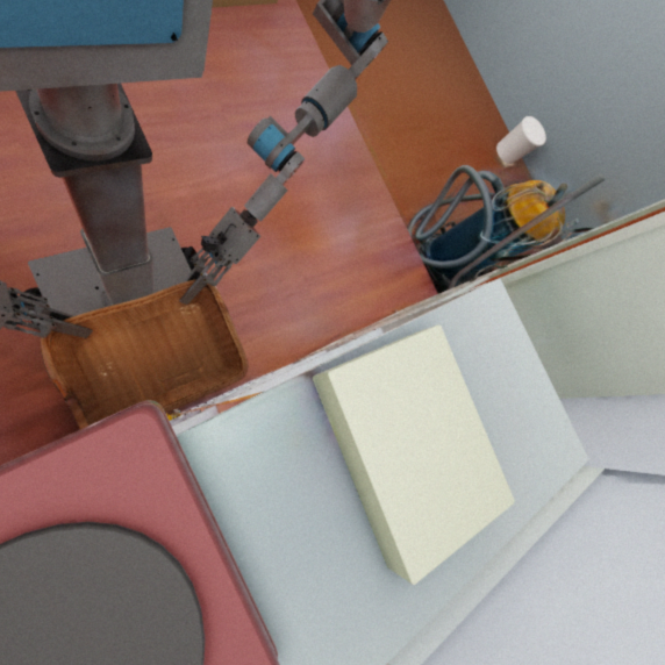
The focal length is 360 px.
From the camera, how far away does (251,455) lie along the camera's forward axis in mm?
351

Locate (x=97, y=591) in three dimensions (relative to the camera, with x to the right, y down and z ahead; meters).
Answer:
(-0.155, 0.170, 0.223)

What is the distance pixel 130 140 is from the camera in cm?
55.9

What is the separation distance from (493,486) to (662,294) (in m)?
0.473

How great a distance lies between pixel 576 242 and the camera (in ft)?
3.343

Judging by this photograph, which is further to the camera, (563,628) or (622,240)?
(622,240)

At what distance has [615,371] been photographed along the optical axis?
0.726 m

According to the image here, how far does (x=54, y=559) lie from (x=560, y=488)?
1.967ft

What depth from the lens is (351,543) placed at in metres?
0.376

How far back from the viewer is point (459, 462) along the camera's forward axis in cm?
40.3

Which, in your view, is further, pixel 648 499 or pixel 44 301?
pixel 44 301

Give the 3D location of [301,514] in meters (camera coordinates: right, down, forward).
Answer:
(-0.033, 0.184, 0.360)

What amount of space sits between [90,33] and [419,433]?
0.523m

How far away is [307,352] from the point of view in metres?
2.056

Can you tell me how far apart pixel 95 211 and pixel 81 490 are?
23.66 inches

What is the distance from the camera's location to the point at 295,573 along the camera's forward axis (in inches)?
13.60
